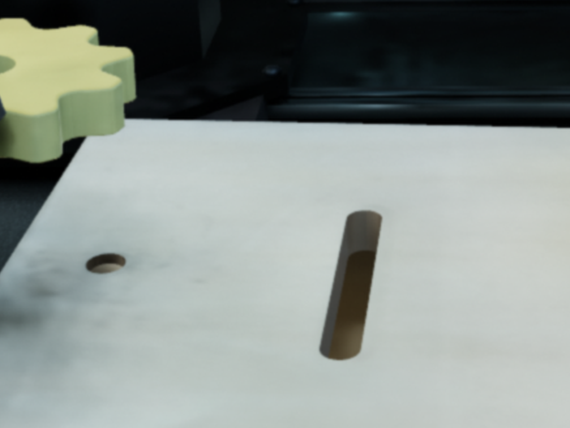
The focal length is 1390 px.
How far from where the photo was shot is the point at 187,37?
60.0cm

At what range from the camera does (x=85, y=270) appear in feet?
0.947

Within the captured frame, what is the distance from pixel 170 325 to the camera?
268 millimetres

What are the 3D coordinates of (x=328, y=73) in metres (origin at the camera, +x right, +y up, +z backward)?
(0.021, 0.068, -0.676)

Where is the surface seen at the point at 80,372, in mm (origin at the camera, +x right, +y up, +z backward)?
(-38, -29, -256)

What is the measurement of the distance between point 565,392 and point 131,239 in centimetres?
10.3

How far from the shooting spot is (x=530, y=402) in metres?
0.241

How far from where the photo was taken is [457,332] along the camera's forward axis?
0.261 meters

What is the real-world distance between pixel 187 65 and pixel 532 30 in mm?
205

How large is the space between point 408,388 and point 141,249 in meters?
0.075

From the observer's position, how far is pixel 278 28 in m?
0.640

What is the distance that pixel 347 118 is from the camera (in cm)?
59.6

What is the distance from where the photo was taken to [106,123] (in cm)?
24.0

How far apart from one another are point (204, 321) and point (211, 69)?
1.116 ft

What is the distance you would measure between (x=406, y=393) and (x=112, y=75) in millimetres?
77

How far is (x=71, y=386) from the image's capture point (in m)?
0.252

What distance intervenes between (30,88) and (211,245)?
71 mm

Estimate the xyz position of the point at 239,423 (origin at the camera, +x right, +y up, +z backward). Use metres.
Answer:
(-0.008, -0.036, -0.240)
